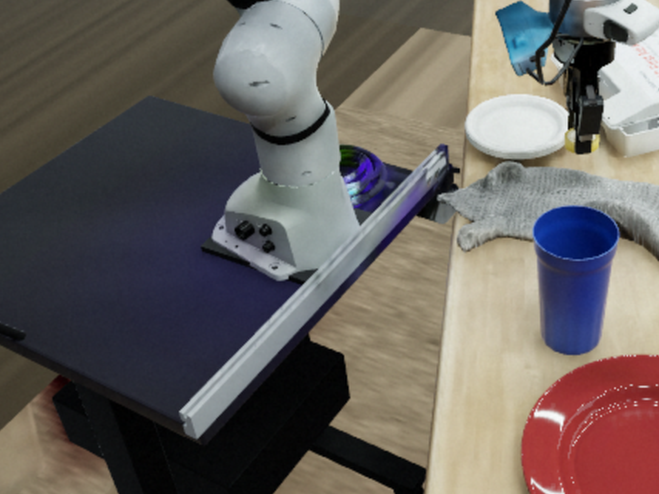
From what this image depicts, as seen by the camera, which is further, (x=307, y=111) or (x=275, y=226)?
(x=275, y=226)

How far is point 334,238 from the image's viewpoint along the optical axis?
1.32 meters

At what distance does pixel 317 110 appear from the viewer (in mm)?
1180

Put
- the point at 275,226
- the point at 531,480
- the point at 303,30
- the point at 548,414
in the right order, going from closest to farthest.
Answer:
the point at 531,480, the point at 548,414, the point at 303,30, the point at 275,226

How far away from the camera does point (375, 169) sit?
1474mm

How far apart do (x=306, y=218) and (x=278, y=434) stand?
0.47m

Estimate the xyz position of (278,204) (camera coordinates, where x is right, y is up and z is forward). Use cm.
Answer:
(-6.9, 5.9, 128.5)

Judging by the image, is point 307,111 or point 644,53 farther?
point 644,53

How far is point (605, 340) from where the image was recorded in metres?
1.02

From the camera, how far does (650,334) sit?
1014 mm

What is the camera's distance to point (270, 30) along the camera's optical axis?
108.5cm

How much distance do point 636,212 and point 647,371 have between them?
0.769 ft

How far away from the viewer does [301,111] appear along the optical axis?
1.16 m

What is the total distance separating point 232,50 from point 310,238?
0.33m

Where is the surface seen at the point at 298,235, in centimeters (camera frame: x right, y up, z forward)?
(-4.2, 1.6, 129.5)

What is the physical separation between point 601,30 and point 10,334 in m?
0.85

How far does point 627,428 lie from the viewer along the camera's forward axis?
36.18 inches

